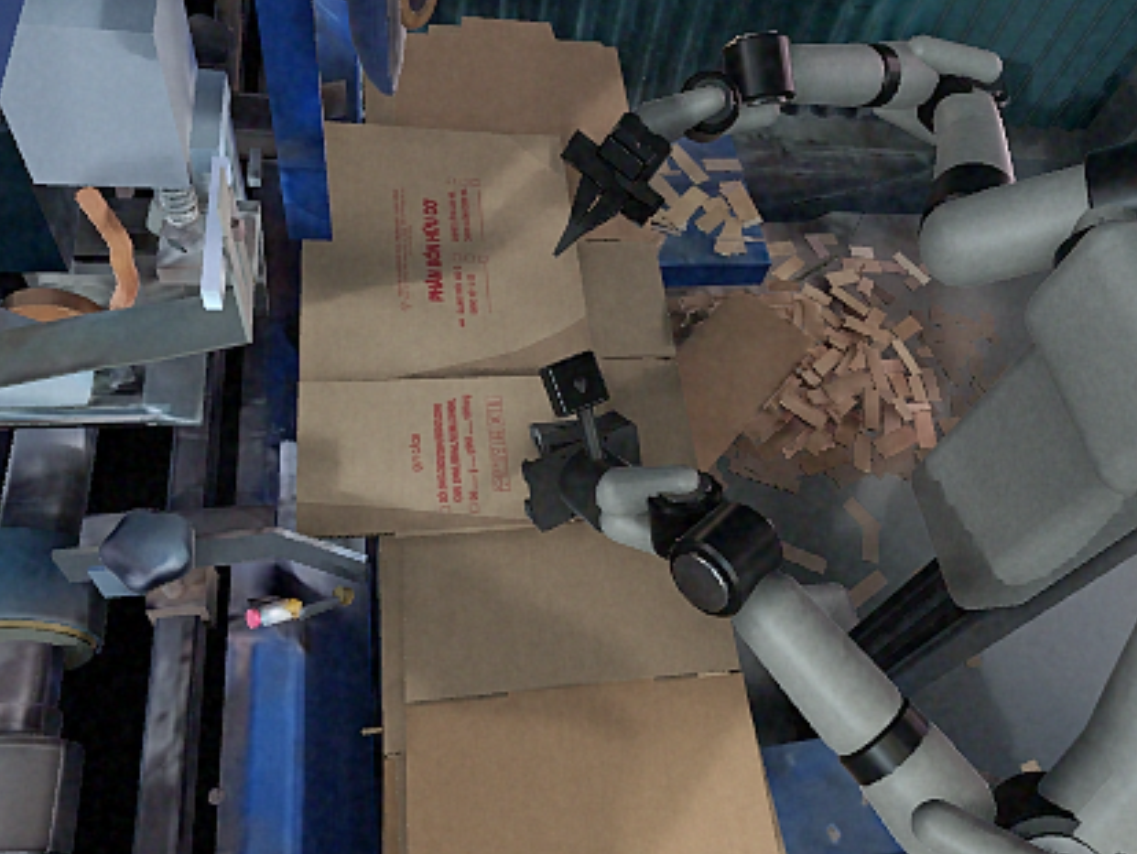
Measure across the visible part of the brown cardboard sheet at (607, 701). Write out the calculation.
Actual size ≈ 27.1 cm
Edge pixels: (406, 735), (743, 679)
Apparent size = √((743 - 406)² + (735 - 679)²) = 342 px
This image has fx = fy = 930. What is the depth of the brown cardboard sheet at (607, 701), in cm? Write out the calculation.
Depth = focal length × actual size / apparent size = 930 × 27.1 / 342 = 73.7 cm
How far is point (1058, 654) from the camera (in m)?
2.056
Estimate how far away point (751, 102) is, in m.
0.870
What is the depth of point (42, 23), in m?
0.478
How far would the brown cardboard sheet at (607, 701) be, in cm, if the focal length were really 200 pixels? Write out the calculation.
Depth = focal length × actual size / apparent size = 200 × 27.1 / 342 = 15.8 cm
